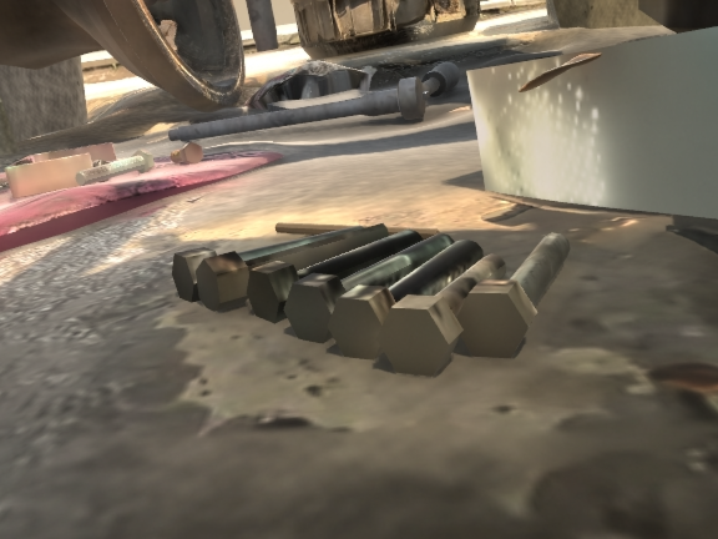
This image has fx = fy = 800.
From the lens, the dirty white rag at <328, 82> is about 109.1 cm away.
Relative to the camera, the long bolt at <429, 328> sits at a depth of 20.3 cm.
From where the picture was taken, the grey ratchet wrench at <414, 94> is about 74.9 cm away.
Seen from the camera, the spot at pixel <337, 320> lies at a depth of 22.5 cm.
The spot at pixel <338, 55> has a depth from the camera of 146.8 cm.
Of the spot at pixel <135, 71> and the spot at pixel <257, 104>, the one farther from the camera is the spot at pixel <257, 104>.
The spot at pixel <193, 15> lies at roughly 121.9 cm from the camera.
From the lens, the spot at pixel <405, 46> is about 144.7 cm away.
